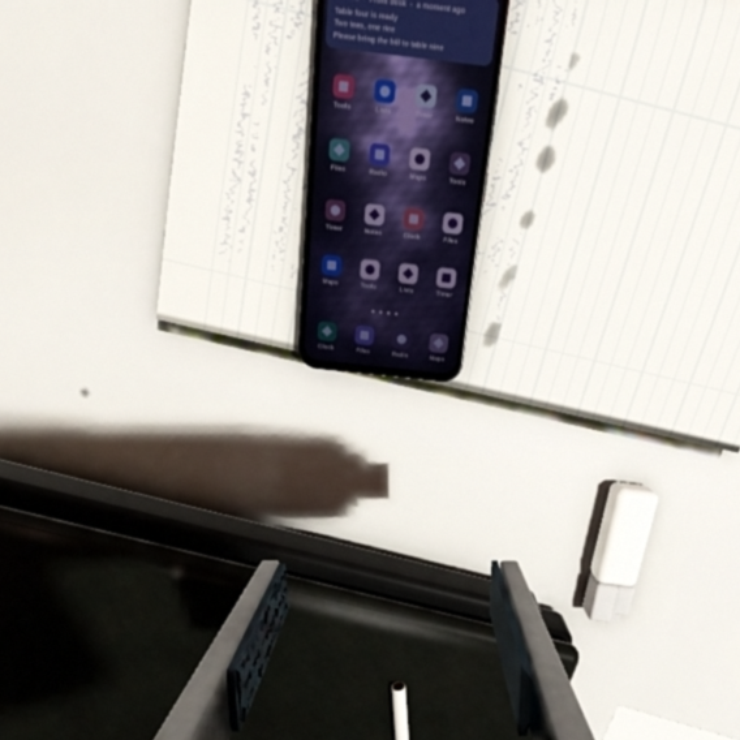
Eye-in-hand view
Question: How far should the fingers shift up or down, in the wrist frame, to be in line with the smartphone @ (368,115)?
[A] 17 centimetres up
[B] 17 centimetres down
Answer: [A]

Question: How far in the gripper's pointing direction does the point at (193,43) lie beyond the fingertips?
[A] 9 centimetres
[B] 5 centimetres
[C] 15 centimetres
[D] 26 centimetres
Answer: [A]

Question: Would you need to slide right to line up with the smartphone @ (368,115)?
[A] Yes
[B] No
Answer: [B]

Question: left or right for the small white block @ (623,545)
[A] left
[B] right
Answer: [B]

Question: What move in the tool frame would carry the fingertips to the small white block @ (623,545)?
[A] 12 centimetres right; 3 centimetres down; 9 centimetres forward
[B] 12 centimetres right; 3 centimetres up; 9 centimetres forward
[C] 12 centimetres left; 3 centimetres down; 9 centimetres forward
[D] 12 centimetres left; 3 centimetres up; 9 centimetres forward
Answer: [A]

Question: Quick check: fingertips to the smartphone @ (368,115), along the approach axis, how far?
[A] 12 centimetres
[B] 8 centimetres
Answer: [B]

